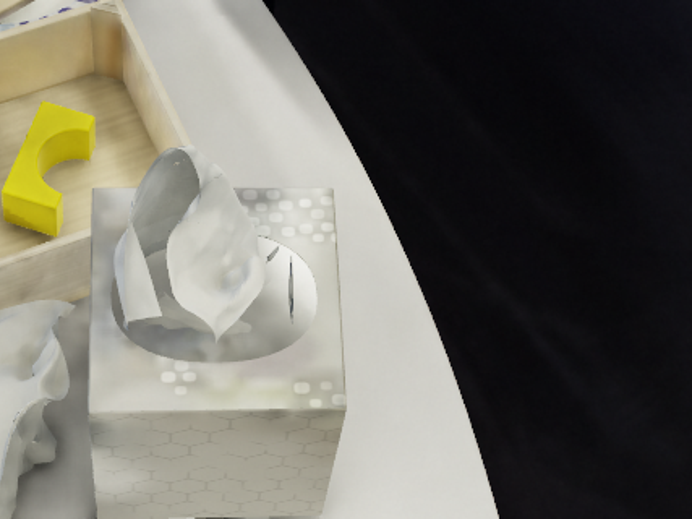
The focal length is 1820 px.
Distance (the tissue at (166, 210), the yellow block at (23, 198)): 0.16 m
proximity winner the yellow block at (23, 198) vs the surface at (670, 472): The yellow block at (23, 198)
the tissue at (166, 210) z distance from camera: 0.80 m
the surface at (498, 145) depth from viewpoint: 1.91 m
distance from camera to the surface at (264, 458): 0.83 m
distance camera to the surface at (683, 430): 1.77 m
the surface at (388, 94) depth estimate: 1.93 m
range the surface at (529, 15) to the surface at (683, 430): 0.50 m
